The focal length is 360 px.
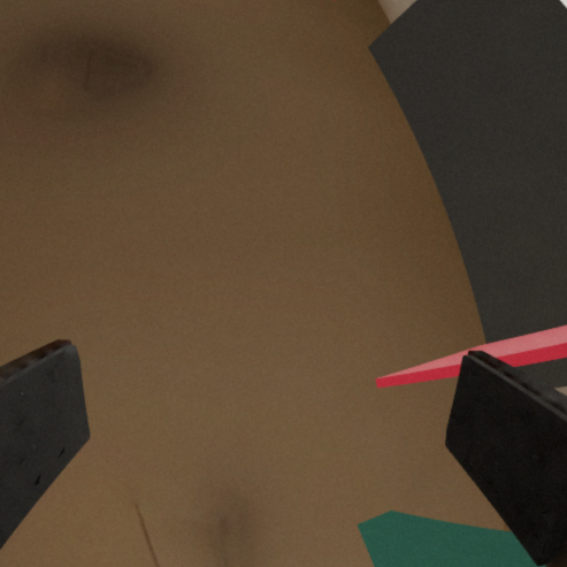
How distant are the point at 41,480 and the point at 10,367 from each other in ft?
0.073

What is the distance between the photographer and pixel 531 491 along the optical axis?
0.139ft

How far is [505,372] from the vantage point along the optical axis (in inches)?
2.39

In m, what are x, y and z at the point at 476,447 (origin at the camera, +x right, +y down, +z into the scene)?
(0.040, 0.033, 0.062)

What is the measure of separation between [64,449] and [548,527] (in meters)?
0.092

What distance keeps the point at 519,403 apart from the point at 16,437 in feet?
0.288

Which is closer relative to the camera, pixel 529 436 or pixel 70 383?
pixel 529 436

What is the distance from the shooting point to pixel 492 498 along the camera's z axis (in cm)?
5.3

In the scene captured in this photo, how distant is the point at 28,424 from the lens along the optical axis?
5.0 centimetres

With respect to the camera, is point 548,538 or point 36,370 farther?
point 36,370

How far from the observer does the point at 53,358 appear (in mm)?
62

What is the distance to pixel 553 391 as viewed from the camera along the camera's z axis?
49 millimetres

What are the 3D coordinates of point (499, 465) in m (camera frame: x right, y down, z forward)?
(0.040, 0.032, 0.053)

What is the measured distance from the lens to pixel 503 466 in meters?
0.052

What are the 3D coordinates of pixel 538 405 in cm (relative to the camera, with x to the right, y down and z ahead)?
(4.2, 1.8, 4.7)

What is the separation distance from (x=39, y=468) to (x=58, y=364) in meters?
0.022

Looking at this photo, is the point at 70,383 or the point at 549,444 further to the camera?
the point at 70,383

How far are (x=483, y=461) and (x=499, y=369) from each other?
0.019 meters

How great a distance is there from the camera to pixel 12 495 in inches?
1.63

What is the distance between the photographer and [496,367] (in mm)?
64
